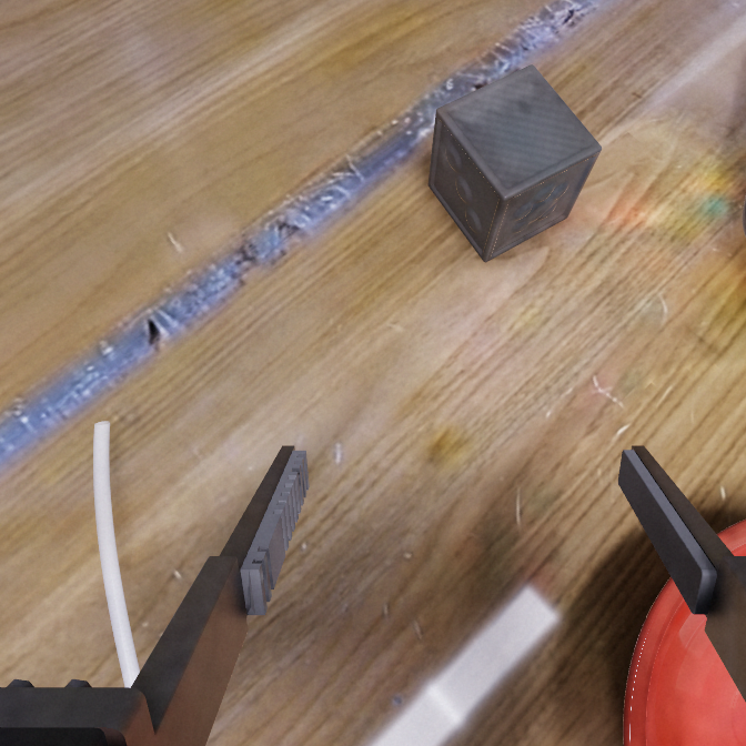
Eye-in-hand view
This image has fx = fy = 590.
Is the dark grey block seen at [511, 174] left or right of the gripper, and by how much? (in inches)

1.0 inches to the right to line up with the dark grey block seen at [511, 174].

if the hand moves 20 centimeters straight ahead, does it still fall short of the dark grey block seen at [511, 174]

no

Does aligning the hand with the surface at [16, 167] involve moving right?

no

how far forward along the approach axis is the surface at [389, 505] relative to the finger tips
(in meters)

Approx. 0.073 meters.

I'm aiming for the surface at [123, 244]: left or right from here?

Left, no doubt.

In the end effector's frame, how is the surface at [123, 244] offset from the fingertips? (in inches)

The fingertips will meet the surface at [123, 244] after a gripper-frame move of 6.3 inches to the left, 1.6 inches up and 5.8 inches forward.

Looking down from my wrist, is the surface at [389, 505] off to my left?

yes

